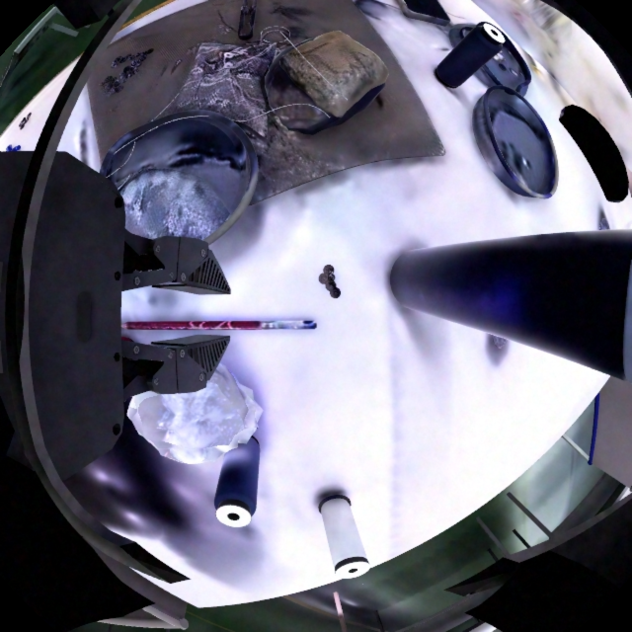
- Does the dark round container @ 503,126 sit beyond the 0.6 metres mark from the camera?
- No
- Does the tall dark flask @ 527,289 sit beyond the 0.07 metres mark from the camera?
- Yes
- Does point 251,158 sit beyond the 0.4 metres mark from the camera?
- No
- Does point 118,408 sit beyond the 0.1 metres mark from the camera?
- No
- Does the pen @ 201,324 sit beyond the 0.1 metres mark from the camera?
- Yes
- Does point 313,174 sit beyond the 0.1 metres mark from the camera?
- Yes
